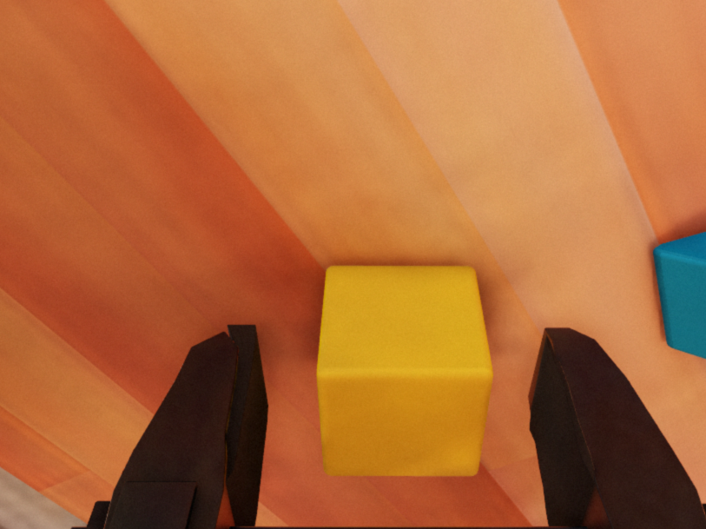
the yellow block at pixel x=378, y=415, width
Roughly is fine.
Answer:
Best guess: 3 cm.
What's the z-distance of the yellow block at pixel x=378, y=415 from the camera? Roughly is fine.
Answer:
12 cm or so.
